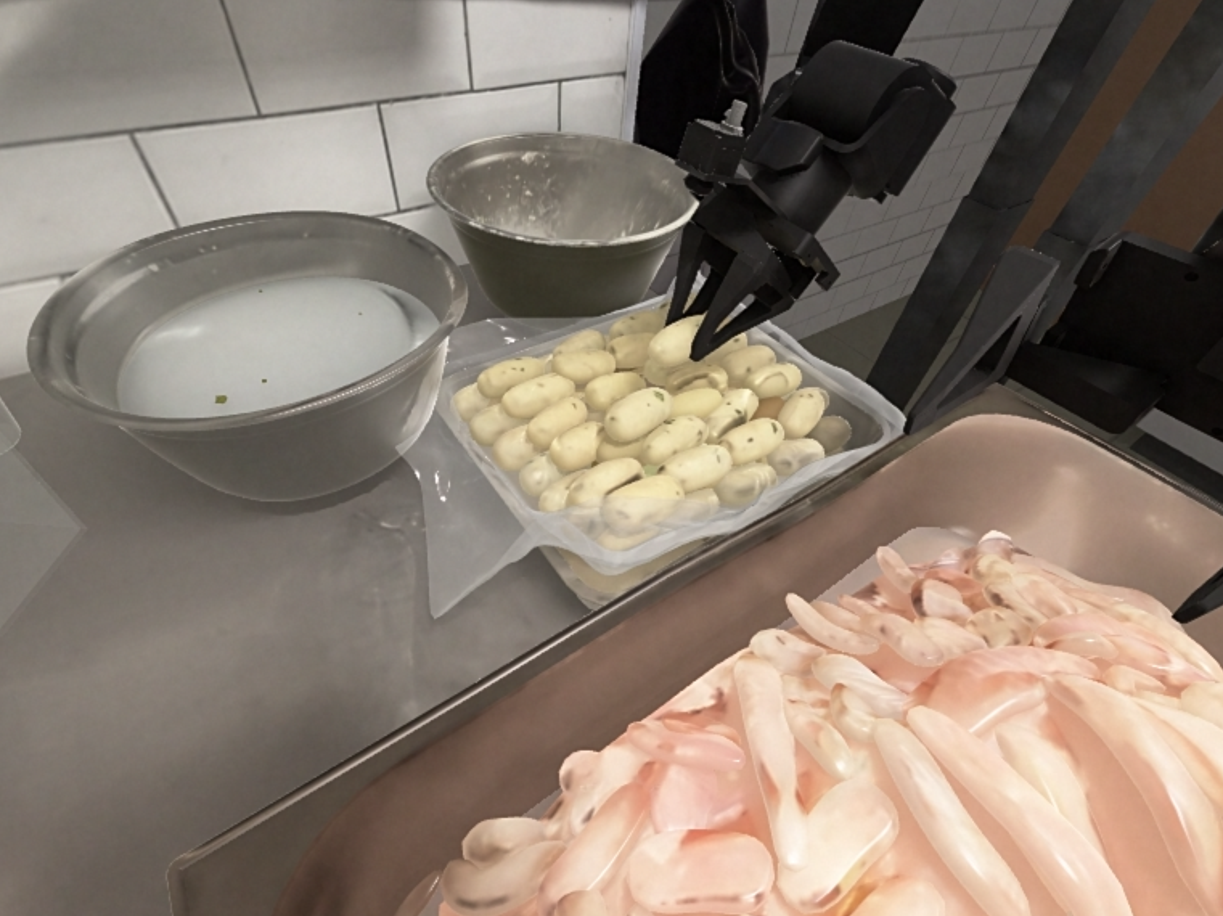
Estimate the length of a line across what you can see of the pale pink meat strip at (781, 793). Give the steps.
True size ≈ 10.3 cm
Endpoints: (753, 656), (798, 872)
Size in the image = sqrt((798 - 753)^2 + (872 - 656)^2) = 221 px
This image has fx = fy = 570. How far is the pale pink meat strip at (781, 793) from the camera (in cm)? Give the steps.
Distance from the camera = focal length * true size / size in the image = 570 * 10.3 / 221 = 26.6 cm
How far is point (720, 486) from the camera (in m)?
0.427
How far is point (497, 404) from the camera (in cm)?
46.1
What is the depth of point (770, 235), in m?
0.383
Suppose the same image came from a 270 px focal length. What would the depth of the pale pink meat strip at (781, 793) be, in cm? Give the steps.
Distance from the camera = focal length * true size / size in the image = 270 * 10.3 / 221 = 12.6 cm
